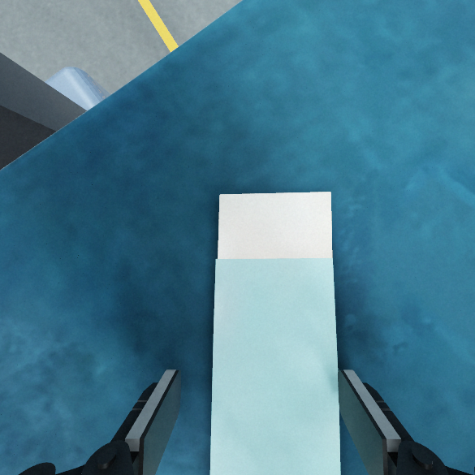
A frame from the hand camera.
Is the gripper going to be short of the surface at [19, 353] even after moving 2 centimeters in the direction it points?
No.

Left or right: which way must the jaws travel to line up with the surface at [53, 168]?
Left.

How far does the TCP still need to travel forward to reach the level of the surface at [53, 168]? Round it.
1 centimeter.

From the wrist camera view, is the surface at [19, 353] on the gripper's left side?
Yes.

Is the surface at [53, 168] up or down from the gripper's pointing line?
Move up.

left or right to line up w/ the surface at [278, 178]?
Right.

